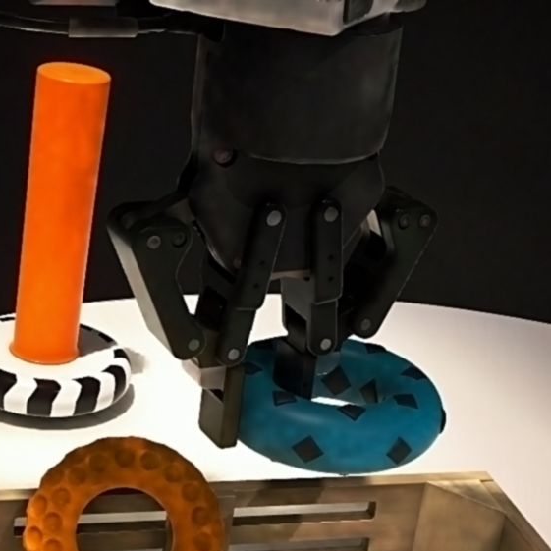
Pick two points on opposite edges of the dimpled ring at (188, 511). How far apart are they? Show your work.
Actual size ≈ 8.8 cm
Edge pixels: (23, 532), (224, 532)
Size in the image = 224 - 23 = 201 px
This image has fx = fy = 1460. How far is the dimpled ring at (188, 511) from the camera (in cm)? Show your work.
Distance from the camera = focal length × actual size / size in the image = 1460 × 8.8 / 201 = 63.9 cm
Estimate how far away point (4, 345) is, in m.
0.85
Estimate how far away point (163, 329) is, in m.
0.55
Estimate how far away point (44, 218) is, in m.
0.80
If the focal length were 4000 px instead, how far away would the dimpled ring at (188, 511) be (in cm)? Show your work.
Distance from the camera = focal length × actual size / size in the image = 4000 × 8.8 / 201 = 175.1 cm
